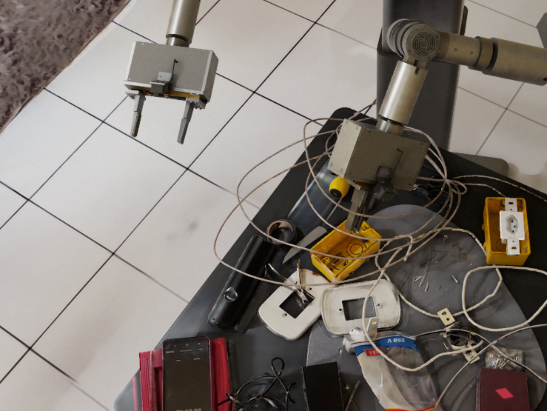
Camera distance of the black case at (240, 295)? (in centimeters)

133 cm

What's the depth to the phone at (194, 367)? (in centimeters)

127 cm

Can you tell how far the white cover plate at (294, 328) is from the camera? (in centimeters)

131 cm

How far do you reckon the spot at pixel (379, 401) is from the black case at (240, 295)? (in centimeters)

28 cm

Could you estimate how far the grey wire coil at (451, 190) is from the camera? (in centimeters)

140 cm

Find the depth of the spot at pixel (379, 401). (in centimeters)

120 cm

